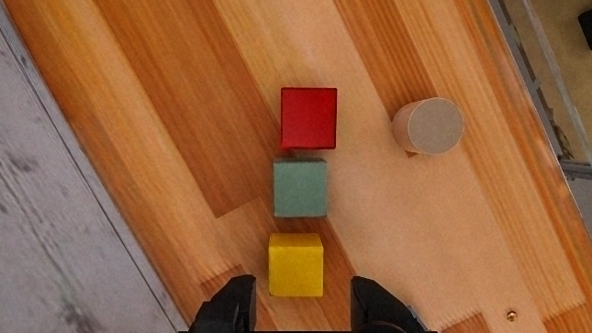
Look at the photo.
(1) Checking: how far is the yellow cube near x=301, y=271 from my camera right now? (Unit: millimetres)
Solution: 197 millimetres.
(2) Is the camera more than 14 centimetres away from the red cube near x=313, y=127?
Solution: Yes.
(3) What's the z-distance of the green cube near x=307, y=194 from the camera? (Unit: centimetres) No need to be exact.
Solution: 19 centimetres.
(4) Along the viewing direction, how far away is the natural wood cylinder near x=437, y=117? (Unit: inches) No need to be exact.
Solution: 7 inches.
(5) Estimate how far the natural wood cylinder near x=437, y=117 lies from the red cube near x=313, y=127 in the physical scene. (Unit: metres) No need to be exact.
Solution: 0.06 metres.
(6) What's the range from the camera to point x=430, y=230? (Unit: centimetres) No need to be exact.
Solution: 23 centimetres.
